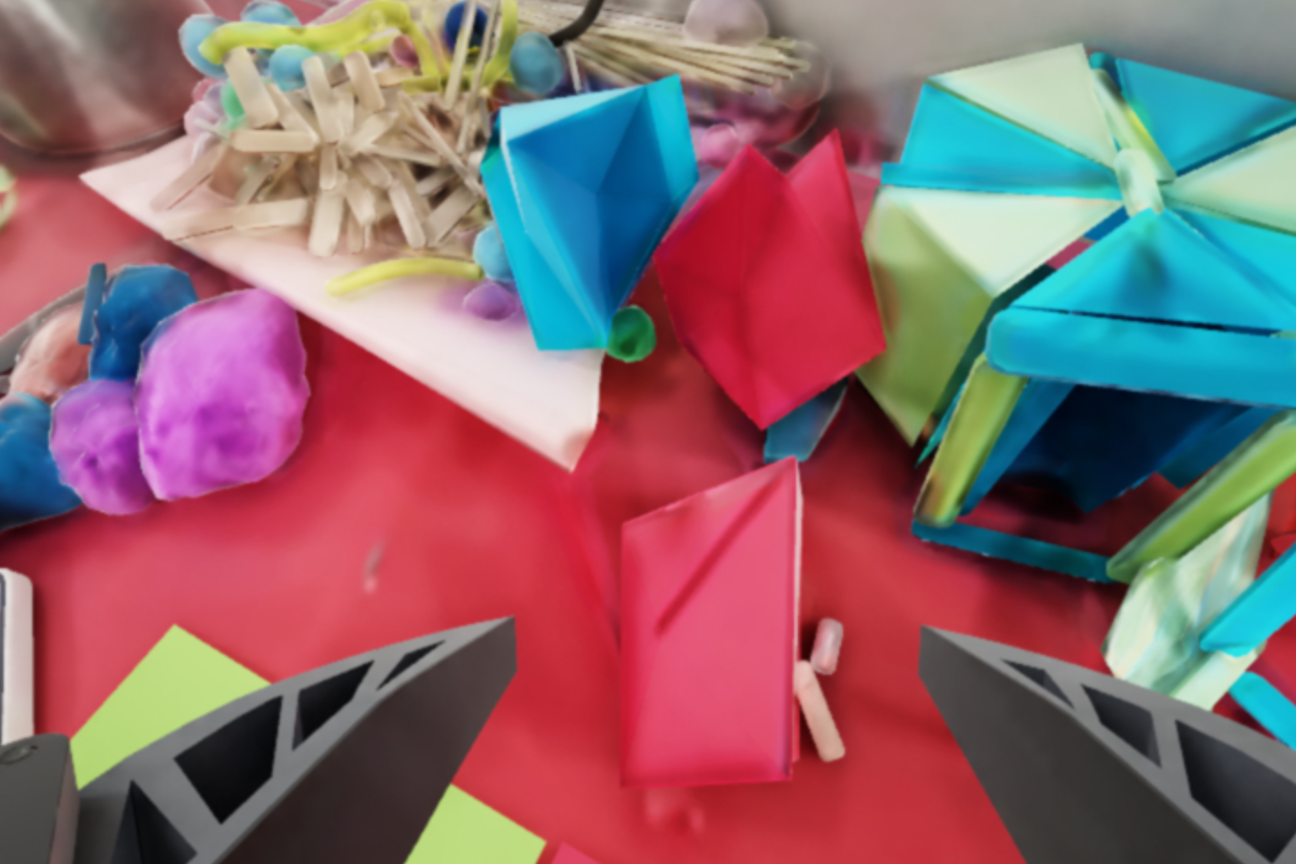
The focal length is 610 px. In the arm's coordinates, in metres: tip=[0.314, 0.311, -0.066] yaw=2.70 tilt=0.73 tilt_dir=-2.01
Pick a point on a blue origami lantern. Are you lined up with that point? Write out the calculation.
Blue origami lantern: pixel (1065, 358)
Where the gripper would land if lowered vertically: (711, 702)
Offset right in the picture ≈ 0.081 m
Offset up in the picture ≈ 0.068 m
Picture right, in the arm's axes = (cos(yaw), sin(yaw)) = (cos(2.70), sin(2.70)) = (-0.904, 0.427)
Picture up, in the arm's axes = (-sin(yaw), cos(yaw)) = (-0.427, -0.904)
Move = offset right × picture right + offset up × picture up = 0.081 × (-0.904, 0.427) + 0.068 × (-0.427, -0.904) = (-0.102, -0.027) m
New position = tip + move = (0.314, 0.311) + (-0.102, -0.027) = (0.212, 0.284) m
Distance to move = √((-0.102)² + (-0.027)²) = 0.106 m
Lined up (within 0.02 m)? 0.106 ≥ 0.02, so no
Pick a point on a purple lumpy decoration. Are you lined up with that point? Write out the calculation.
Purple lumpy decoration: pixel (249, 365)
Where the gripper would land if lowered vertically: (711, 702)
Offset right in the picture ≈ -0.176 m
Offset up in the picture ≈ 0.120 m
Picture right, in the arm's axes = (cos(yaw), sin(yaw)) = (cos(2.70), sin(2.70)) = (-0.904, 0.427)
Picture up, in the arm's axes = (-sin(yaw), cos(yaw)) = (-0.427, -0.904)
Move = offset right × picture right + offset up × picture up = -0.176 × (-0.904, 0.427) + 0.120 × (-0.427, -0.904) = (0.108, -0.184) m
New position = tip + move = (0.314, 0.311) + (0.108, -0.184) = (0.422, 0.127) m
Distance to move = √(0.108² + (-0.184)²) = 0.213 m
Lined up (within 0.02 m)? 0.213 ≥ 0.02, so no
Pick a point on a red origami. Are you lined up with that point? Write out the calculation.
Red origami: pixel (809, 314)
Where the gripper would land if lowered vertically: (711, 702)
Offset right in the picture ≈ 0.034 m
Offset up in the picture ≈ 0.120 m
Picture right, in the arm's axes = (cos(yaw), sin(yaw)) = (cos(2.70), sin(2.70)) = (-0.904, 0.427)
Picture up, in the arm's axes = (-sin(yaw), cos(yaw)) = (-0.427, -0.904)
Move = offset right × picture right + offset up × picture up = 0.034 × (-0.904, 0.427) + 0.120 × (-0.427, -0.904) = (-0.082, -0.094) m
New position = tip + move = (0.314, 0.311) + (-0.082, -0.094) = (0.232, 0.217) m
Distance to move = √((-0.082)² + (-0.094)²) = 0.125 m
Lined up (within 0.02 m)? 0.125 ≥ 0.02, so no
